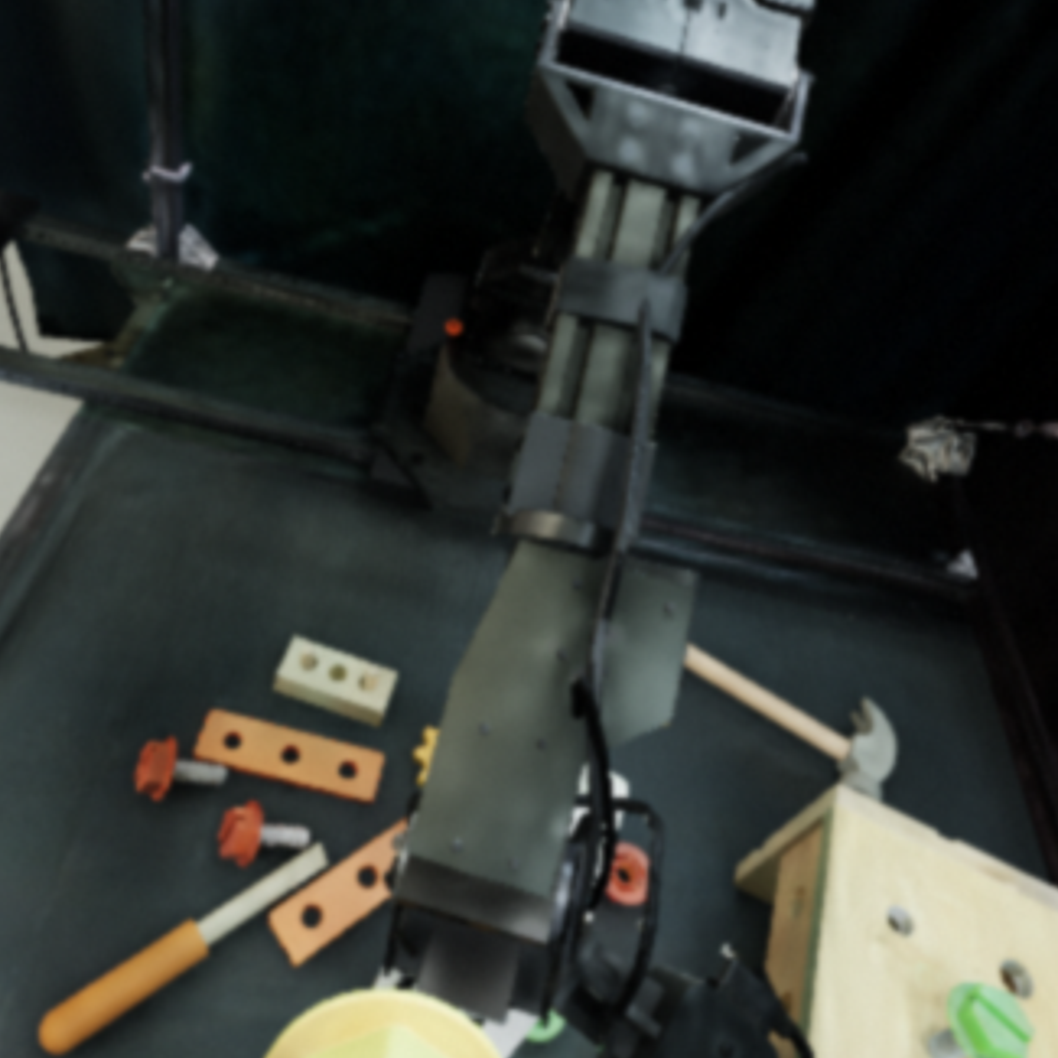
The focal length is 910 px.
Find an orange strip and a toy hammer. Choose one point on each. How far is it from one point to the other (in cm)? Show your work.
Orange strip: at (262, 760), depth ≈ 54.4 cm
Toy hammer: at (867, 766), depth ≈ 61.5 cm
Difference across the image ≈ 39.3 cm
Depth difference = 61.5 − 54.4 = 7.1 cm
Total distance = √(difference across the image² + depth difference²) = √(39.3² + 7.1²) = 39.9 cm
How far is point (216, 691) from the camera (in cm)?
57.3
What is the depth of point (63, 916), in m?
0.474
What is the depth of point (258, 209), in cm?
79.0
